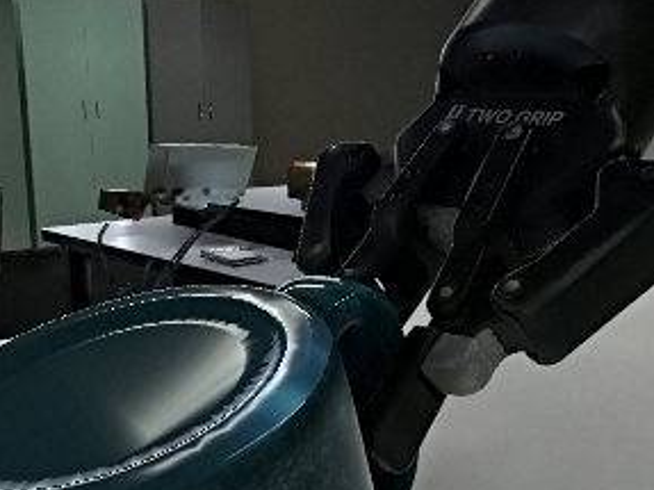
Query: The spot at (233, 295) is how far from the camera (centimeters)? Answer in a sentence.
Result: The spot at (233, 295) lies at roughly 20cm from the camera.
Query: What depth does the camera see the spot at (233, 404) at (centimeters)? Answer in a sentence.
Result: From the viewpoint of this photo, the spot at (233, 404) is 16cm away.
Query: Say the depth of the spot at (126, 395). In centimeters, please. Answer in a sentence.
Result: The spot at (126, 395) is at a depth of 17cm.
